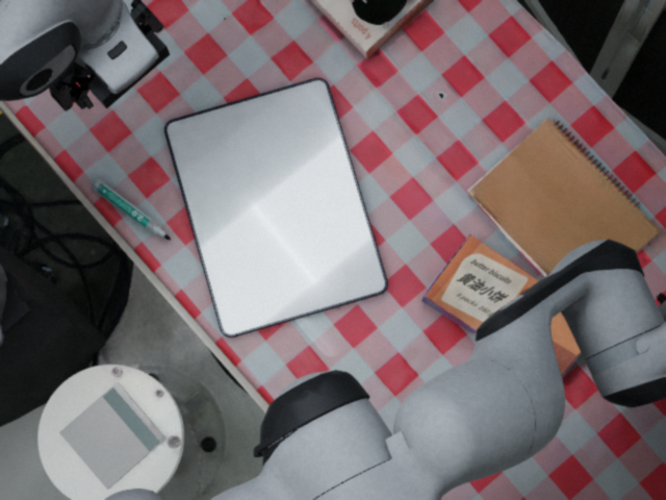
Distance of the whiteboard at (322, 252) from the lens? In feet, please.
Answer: 7.1
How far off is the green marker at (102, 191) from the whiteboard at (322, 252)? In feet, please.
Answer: 1.0
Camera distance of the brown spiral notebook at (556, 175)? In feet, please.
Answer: 7.1
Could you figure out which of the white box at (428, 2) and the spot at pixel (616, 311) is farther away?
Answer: white box at (428, 2)
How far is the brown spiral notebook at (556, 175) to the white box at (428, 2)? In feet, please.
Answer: 0.9
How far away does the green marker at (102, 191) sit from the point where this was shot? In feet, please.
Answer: 7.2
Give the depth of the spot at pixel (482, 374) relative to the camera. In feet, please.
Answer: 5.1
